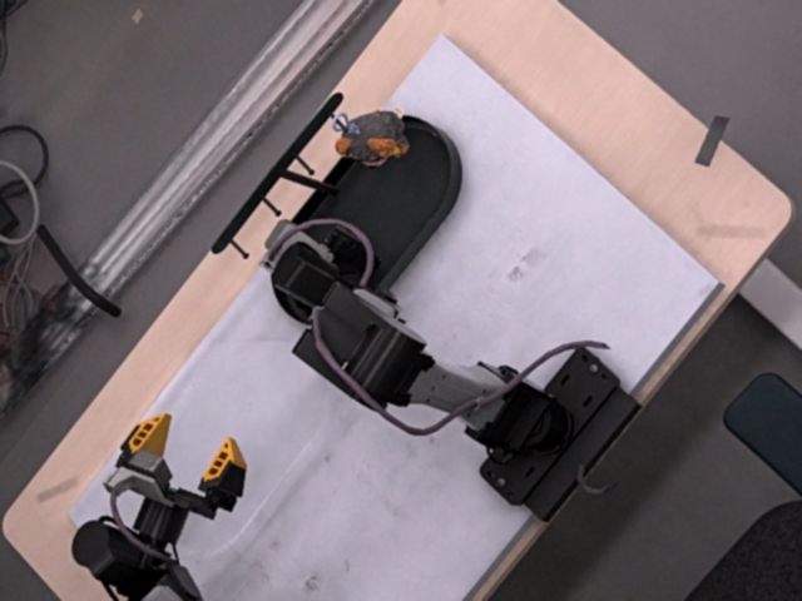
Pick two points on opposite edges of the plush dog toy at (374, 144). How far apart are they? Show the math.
Real size ≈ 6.5 cm
Endpoints: (364, 114), (381, 163)
Apparent size = sqrt((381 - 364)^2 + (163 - 114)^2) = 52 px
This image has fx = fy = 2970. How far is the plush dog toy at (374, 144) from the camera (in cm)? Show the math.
Distance from the camera = focal length * real size / apparent size = 2970 * 6.5 / 52 = 371.2 cm
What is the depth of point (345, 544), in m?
3.629
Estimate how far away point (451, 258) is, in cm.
362.7
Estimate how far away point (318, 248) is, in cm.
356.9
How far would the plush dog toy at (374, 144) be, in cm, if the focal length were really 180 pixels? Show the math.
Distance from the camera = focal length * real size / apparent size = 180 * 6.5 / 52 = 22.5 cm
